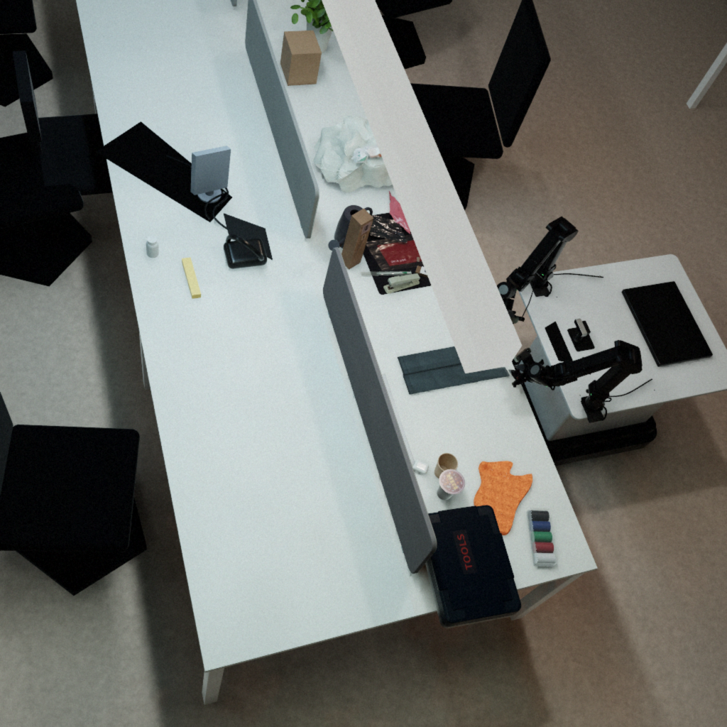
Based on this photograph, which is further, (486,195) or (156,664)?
(486,195)

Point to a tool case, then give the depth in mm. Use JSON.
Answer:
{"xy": [473, 565], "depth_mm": 2834}

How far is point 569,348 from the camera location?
3.469 metres

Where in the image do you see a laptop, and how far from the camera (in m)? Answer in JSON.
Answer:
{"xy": [676, 341], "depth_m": 3.540}

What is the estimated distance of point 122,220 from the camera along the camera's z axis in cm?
338.9

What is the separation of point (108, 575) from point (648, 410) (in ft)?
8.145

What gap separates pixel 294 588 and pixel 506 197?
9.514 feet

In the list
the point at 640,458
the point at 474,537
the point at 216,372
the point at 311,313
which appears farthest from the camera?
the point at 640,458

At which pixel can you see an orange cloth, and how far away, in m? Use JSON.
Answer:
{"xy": [509, 496], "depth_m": 3.076}

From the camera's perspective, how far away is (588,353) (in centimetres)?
347.2

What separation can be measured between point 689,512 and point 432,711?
1601mm

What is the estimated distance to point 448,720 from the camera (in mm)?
3381

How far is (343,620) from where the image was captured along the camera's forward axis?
2757 millimetres

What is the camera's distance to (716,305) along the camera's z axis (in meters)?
4.757

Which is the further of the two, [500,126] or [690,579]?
[500,126]

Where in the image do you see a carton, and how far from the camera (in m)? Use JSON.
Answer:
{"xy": [305, 48], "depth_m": 3.816}

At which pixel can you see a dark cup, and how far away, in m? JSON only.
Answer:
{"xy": [456, 483], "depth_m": 2.950}

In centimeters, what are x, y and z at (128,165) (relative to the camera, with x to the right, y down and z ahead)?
(-98.0, -82.8, 353.3)

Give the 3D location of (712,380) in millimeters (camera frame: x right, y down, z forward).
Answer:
(1442, 69, 3497)

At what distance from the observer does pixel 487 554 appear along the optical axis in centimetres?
286.3

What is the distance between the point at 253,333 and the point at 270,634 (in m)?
1.126

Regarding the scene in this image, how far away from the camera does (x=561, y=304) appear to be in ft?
11.728
